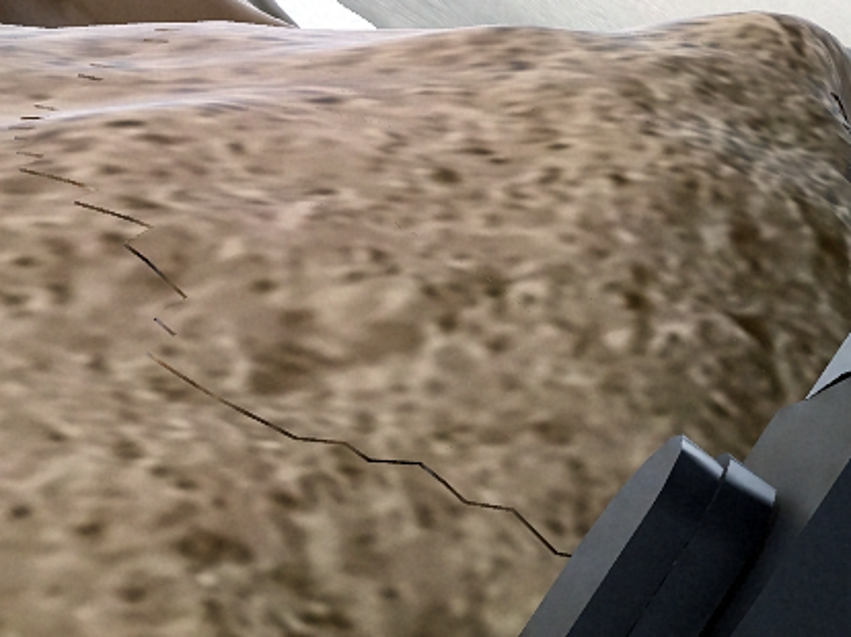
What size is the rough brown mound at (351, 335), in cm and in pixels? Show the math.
Actual size ~ 7.4 cm
Endpoints: (177, 242), (476, 403)
Apparent size = sqrt((476 - 177)**2 + (403 - 242)**2) = 340 px
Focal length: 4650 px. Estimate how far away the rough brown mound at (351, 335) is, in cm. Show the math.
Depth = focal length * actual size / apparent size = 4650 * 7.4 / 340 = 101.2 cm
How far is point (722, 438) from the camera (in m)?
0.969
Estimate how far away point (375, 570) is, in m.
0.924
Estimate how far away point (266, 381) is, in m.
0.964
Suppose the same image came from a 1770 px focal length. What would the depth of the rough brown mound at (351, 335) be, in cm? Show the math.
Depth = focal length * actual size / apparent size = 1770 * 7.4 / 340 = 38.5 cm
